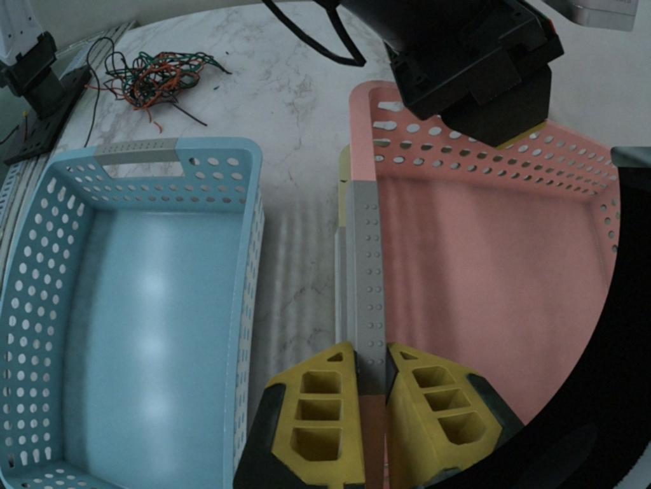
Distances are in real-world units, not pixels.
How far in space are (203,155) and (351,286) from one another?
0.142 meters

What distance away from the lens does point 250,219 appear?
0.157 meters

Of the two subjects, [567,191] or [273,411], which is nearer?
[273,411]

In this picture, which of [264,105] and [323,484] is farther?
[264,105]

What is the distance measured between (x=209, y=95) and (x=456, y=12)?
1.055 feet

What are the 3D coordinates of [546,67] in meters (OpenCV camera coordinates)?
(0.095, -0.076, 0.083)

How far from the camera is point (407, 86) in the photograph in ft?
0.327

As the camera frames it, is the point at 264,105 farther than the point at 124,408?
Yes

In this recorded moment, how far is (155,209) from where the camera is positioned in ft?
0.792

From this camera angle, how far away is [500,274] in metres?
0.192

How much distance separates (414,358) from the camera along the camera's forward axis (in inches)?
3.57

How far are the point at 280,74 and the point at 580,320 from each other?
0.433 m

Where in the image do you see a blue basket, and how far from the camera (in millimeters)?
(128,421), 173 millimeters

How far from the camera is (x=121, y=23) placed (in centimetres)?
41.3

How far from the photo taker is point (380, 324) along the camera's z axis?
0.095 m

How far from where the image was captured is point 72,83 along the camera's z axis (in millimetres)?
302

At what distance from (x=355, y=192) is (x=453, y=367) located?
0.238 feet

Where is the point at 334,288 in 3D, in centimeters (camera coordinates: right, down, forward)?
(0.7, 3.6, 23.3)
